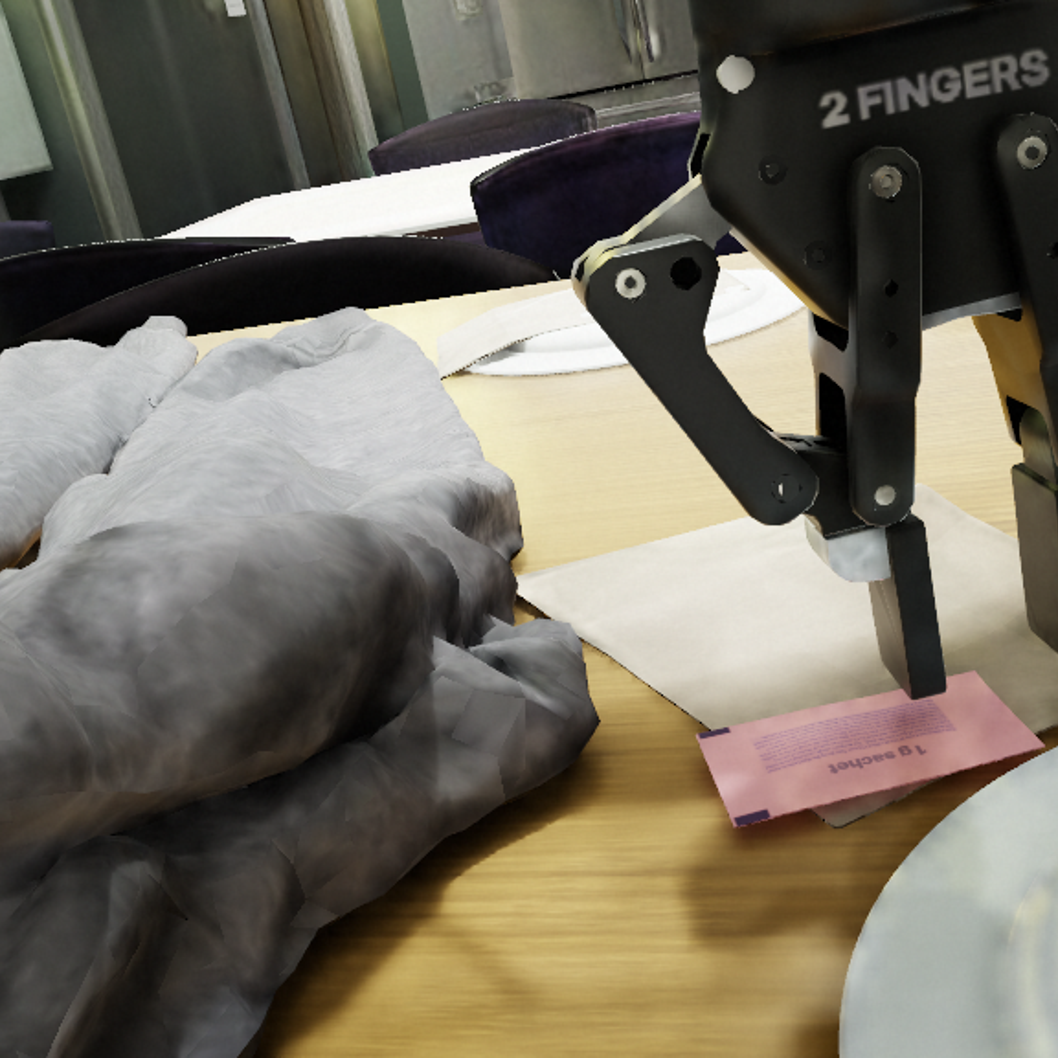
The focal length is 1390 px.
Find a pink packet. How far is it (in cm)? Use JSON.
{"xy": [796, 748], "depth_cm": 28.1}
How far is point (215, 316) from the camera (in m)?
1.060
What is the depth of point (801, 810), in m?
0.269
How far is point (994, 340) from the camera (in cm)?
27.2
